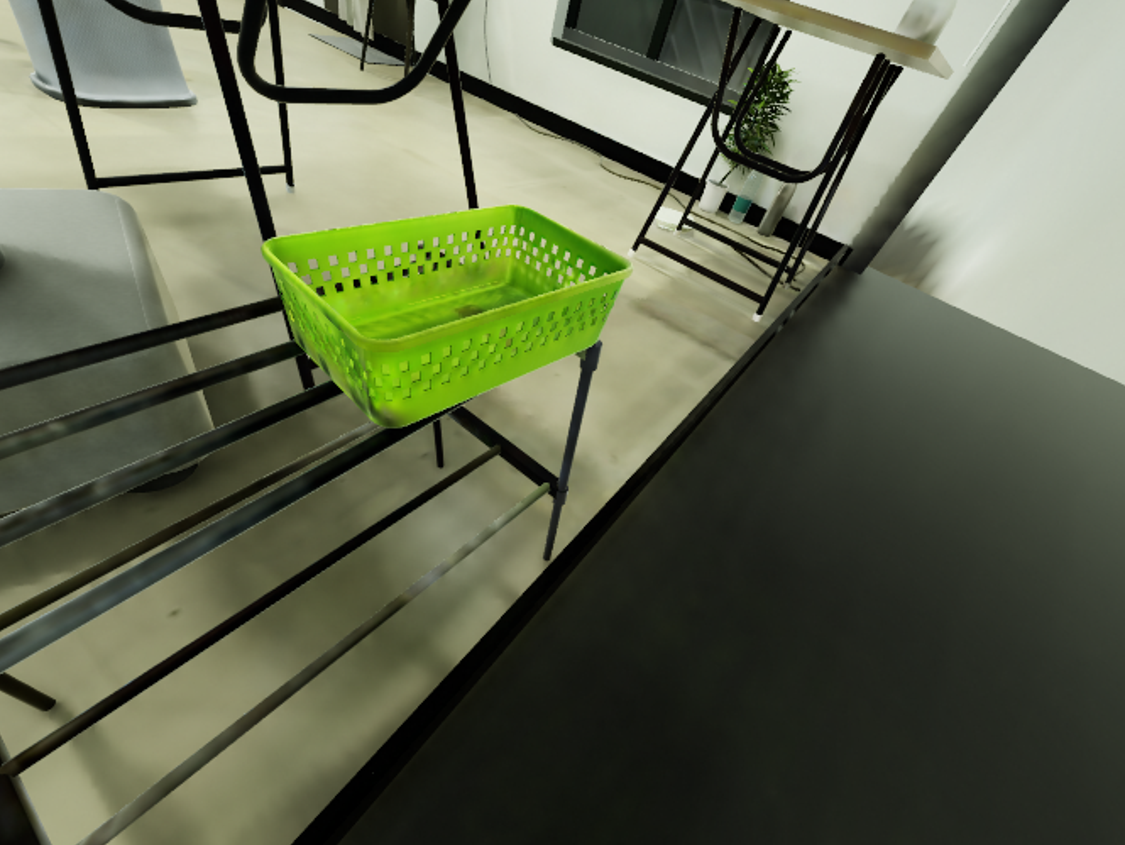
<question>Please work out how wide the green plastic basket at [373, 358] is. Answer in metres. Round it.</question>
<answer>0.27 metres</answer>
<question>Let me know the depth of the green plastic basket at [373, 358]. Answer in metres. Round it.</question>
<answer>0.28 metres</answer>
